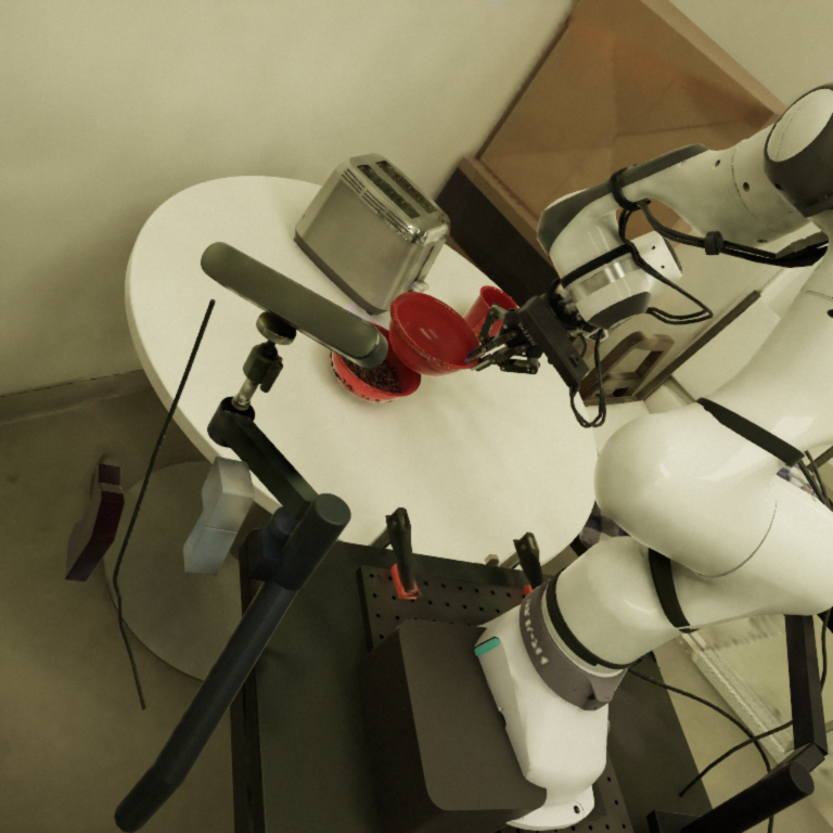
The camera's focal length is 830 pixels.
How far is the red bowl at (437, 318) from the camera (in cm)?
136.7
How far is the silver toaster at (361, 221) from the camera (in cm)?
146.3
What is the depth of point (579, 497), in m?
1.479
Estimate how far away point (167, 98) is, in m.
1.426
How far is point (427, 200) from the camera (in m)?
1.489
